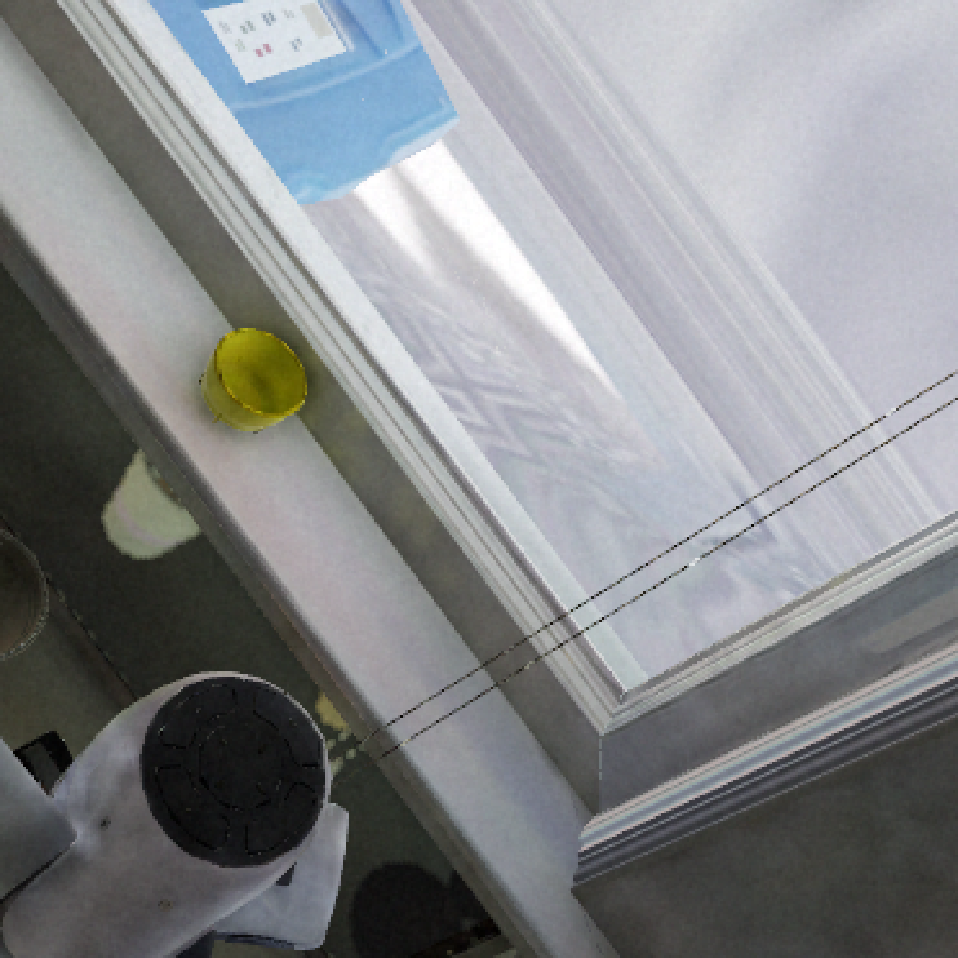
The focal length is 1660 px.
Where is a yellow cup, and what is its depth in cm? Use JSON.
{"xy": [236, 362], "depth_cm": 98.7}
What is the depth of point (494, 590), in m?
0.980
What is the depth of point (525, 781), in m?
0.993
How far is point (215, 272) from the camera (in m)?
0.994
